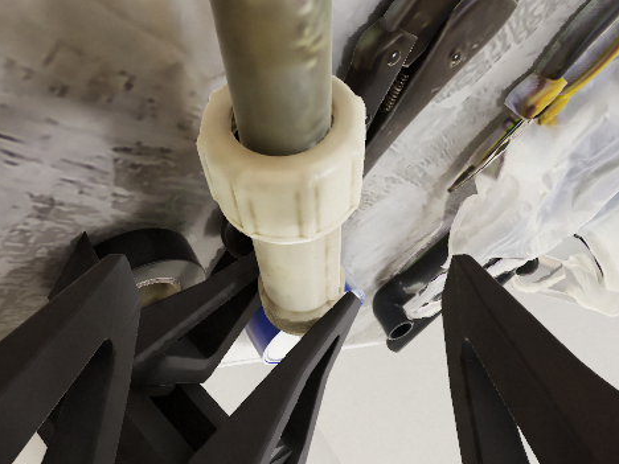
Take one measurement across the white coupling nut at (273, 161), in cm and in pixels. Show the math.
True span ~ 3.7 cm
Edges: (202, 166), (363, 156)
Span in the image = sqrt((363 - 202)**2 + (166 - 156)**2) = 161 px
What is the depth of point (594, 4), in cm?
27.9
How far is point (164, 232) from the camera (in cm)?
22.4
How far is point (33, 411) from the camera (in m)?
0.065
